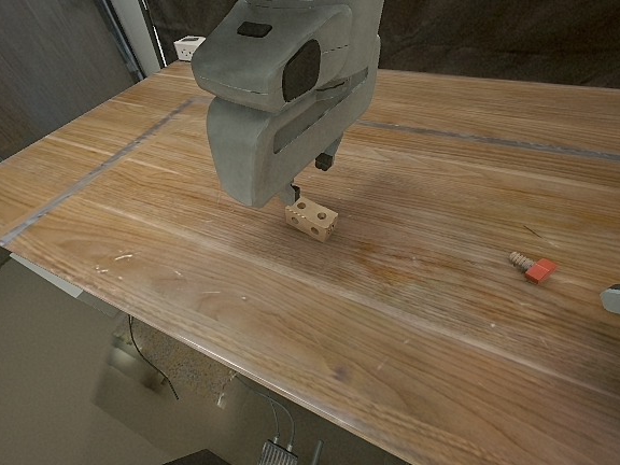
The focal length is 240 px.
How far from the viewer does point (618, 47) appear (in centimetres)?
55.3

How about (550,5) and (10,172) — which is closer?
(10,172)

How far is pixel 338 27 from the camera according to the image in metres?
0.133

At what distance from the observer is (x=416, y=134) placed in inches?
18.55

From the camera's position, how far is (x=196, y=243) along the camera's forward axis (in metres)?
0.302

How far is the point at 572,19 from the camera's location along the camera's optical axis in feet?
1.751

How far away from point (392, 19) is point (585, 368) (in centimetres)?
69.6

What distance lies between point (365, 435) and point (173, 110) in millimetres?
655

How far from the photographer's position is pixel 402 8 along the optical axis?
1.859 feet

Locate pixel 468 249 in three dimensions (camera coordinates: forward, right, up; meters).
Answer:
(0.321, 0.182, -0.021)

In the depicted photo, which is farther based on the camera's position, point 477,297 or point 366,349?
point 477,297

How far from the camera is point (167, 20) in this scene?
728 millimetres

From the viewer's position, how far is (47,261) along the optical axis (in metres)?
0.272

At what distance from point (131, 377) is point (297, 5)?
1.307 m

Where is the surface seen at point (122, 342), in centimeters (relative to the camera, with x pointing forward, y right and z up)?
(98.0, -87.3, -50.4)

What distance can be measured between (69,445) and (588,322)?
1.441m

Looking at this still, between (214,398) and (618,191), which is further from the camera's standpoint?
(214,398)
